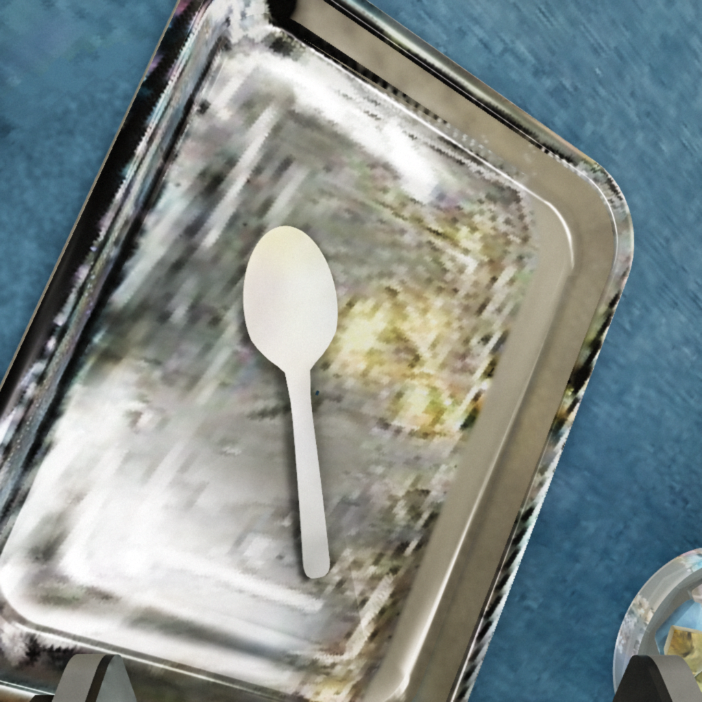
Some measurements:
Is it the case that the surface at (165, 116) is closer to the camera than the surface at (589, 291)?
(1) No (2) Yes
Answer: 2
Does the camera see the surface at (127, 158) at a greater distance than the surface at (685, 387)?
(1) No (2) Yes
Answer: 1
Estimate the distance from the camera to the white spoon at (281, 301).
(1) 5.0 cm (2) 2.4 cm (3) 10.6 cm (4) 22.4 cm
Answer: 4
Depth to the surface at (59, 214), please.
(1) 36.1 cm (2) 20.7 cm
Answer: 2
